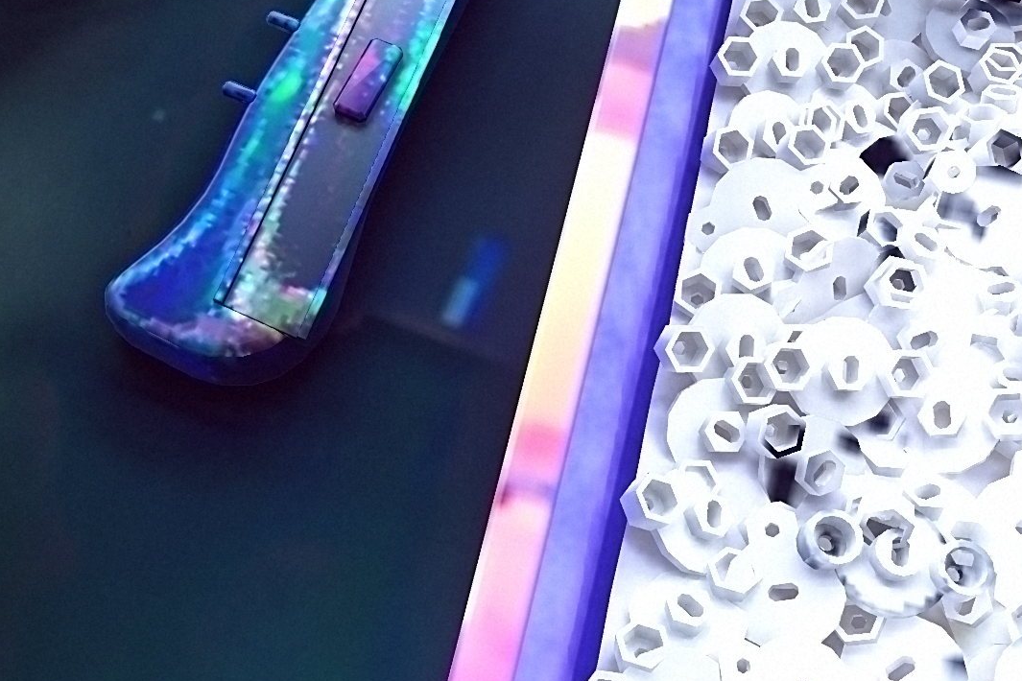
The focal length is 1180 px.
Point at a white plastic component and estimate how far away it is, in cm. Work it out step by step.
Location: (918, 561)
Edge pixels: (802, 559), (994, 568)
Apparent size = √((994 − 802)² + (568 − 559)²) = 192 px
Physical size ≈ 2.8 cm
Depth = focal length × physical size / apparent size = 1180 × 2.8 / 192 = 17.2 cm
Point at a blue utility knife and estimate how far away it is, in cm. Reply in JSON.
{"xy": [273, 246], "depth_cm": 21.5}
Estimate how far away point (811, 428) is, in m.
0.193
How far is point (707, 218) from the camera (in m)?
0.213
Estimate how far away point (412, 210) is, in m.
0.237
